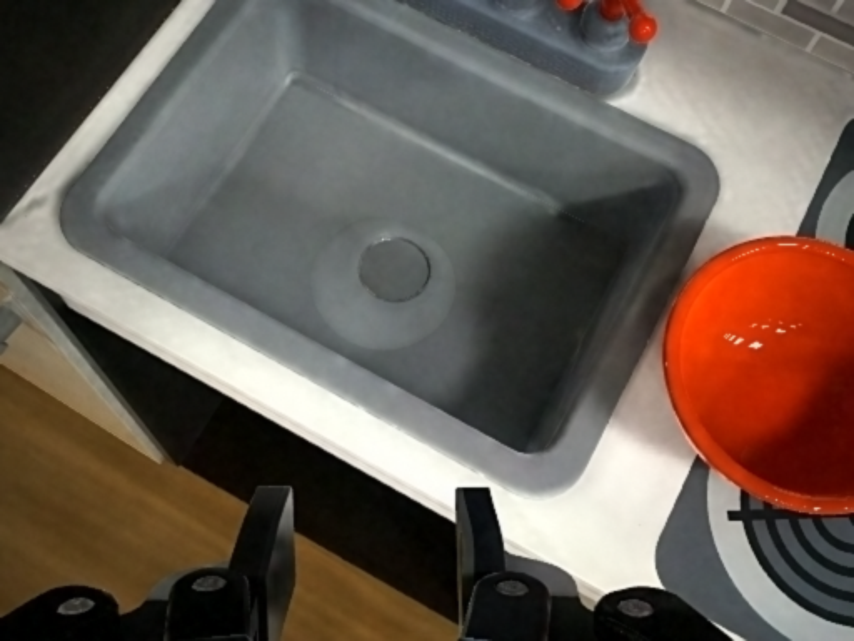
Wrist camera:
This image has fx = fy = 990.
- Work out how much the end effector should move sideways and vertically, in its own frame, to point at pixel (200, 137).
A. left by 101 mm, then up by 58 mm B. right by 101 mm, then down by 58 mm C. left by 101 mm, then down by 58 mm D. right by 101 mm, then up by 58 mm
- A. left by 101 mm, then up by 58 mm
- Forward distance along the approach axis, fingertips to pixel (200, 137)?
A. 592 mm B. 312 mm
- B. 312 mm
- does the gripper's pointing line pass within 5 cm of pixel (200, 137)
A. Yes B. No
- B. No
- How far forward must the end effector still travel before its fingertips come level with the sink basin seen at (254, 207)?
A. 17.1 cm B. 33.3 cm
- B. 33.3 cm
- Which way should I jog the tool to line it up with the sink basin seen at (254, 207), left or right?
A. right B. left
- B. left
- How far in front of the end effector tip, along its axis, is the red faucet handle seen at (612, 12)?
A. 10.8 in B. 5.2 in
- A. 10.8 in
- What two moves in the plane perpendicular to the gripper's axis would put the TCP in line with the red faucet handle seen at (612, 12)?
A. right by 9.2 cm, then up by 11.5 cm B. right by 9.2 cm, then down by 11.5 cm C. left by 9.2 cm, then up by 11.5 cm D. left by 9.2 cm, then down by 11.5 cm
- A. right by 9.2 cm, then up by 11.5 cm
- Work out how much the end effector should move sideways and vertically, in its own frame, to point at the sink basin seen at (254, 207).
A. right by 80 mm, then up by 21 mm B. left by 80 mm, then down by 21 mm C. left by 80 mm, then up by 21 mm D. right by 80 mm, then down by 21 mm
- C. left by 80 mm, then up by 21 mm
